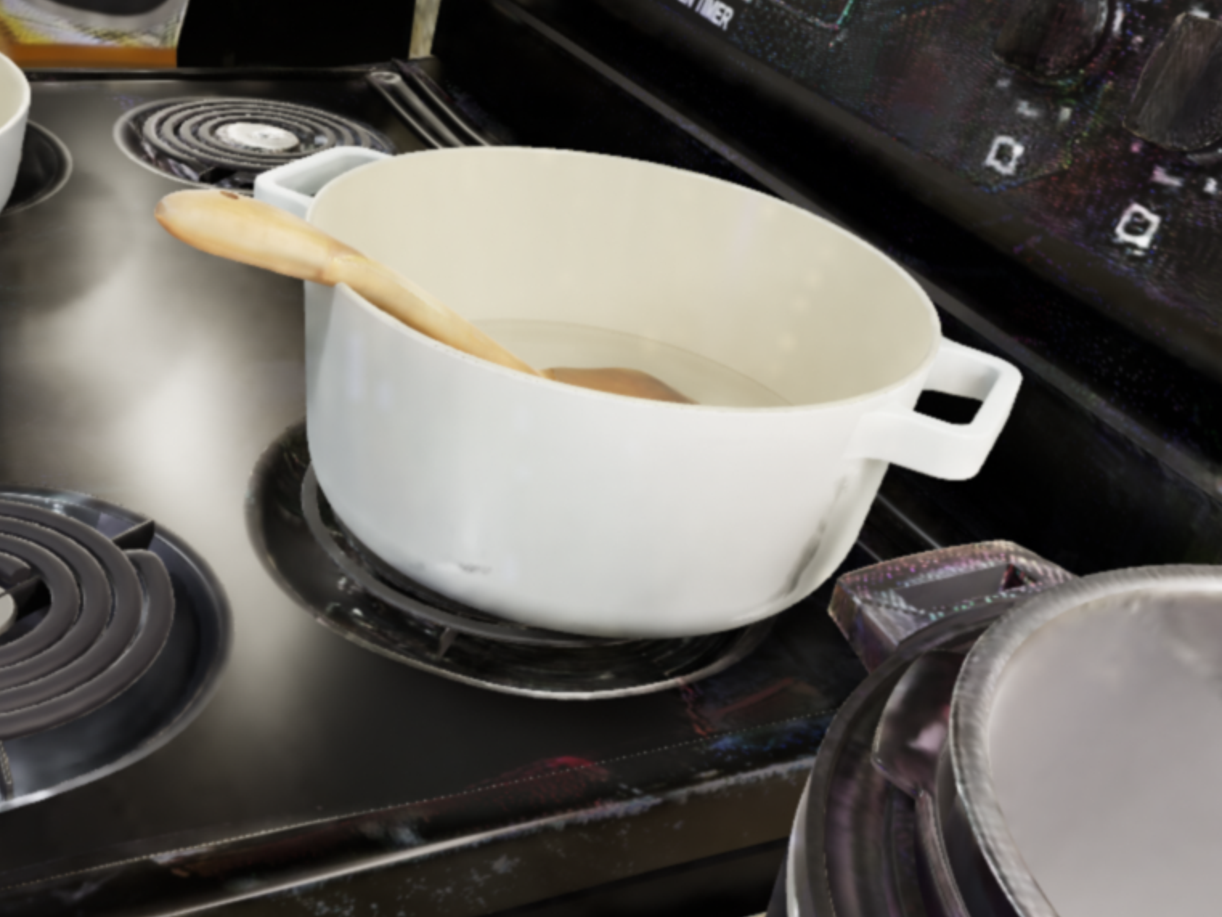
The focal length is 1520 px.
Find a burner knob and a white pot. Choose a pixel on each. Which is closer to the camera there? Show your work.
Burner knob: at (1036, 31), depth ≈ 57.9 cm
White pot: at (716, 352), depth ≈ 70.9 cm
Depths: 57.9 < 70.9
Answer: burner knob
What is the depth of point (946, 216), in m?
0.640
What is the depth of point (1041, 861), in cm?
39.8
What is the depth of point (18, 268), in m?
0.772
